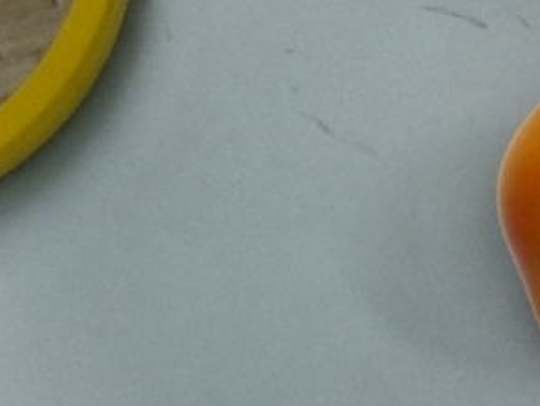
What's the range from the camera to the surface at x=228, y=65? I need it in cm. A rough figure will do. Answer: ~34 centimetres
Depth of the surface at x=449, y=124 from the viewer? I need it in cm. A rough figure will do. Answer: ~33 centimetres
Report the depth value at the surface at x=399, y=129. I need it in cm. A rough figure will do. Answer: ~33 centimetres
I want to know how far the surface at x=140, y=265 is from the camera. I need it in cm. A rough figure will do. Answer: ~32 centimetres
